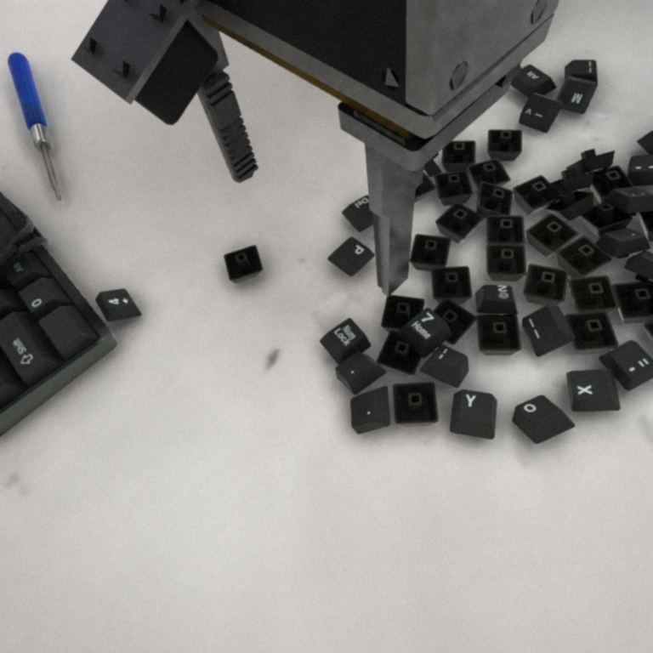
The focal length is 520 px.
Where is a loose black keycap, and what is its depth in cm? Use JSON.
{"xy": [350, 258], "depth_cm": 26.3}
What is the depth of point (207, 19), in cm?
14.8
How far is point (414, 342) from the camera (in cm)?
23.7
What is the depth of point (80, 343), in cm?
25.6
